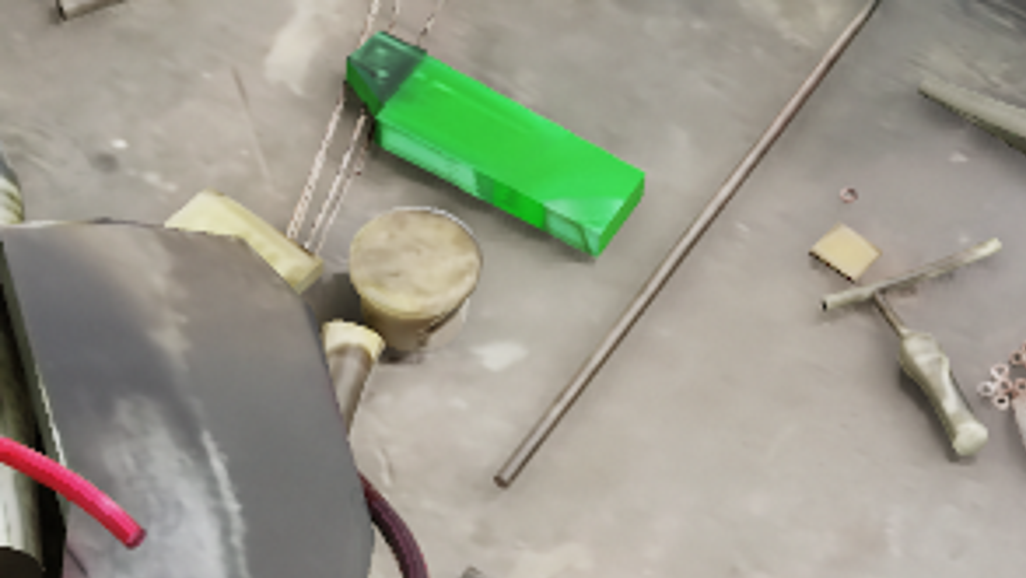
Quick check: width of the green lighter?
0.03 m

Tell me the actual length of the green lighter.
0.08 m

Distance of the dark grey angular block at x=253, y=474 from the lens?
1.48 m

